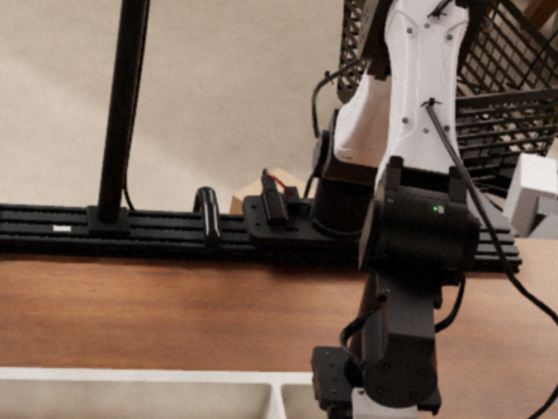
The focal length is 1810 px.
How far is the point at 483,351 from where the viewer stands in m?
1.851

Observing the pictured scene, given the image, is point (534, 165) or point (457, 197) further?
point (534, 165)

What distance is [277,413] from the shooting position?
1657 millimetres

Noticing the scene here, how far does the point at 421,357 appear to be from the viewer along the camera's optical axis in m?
1.361

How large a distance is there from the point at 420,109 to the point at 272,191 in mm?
498

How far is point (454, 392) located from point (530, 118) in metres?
1.550

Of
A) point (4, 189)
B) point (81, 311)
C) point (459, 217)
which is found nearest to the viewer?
point (459, 217)

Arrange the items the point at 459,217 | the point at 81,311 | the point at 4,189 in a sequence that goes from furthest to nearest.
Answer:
the point at 4,189 > the point at 81,311 > the point at 459,217

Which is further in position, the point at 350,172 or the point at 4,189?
the point at 4,189

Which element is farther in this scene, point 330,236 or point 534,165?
point 534,165

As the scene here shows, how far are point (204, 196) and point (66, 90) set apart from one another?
61.04 inches

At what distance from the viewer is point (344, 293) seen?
1.887 meters

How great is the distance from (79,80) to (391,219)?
2.138m

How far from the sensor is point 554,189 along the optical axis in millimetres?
3124

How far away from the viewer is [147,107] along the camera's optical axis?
11.224 feet

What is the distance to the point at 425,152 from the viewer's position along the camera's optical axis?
55.82 inches

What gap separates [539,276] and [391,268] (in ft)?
1.927

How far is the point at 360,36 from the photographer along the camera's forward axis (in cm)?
160.7

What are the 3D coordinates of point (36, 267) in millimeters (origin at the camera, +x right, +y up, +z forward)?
(-245, -58, 1838)

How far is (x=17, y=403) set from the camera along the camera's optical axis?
1.639 m

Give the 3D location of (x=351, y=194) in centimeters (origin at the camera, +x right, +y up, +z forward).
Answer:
(7.5, 1.5, 186.0)

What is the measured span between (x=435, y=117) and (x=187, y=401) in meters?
0.409

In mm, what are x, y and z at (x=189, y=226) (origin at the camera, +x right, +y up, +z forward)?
(-94, -18, 1901)
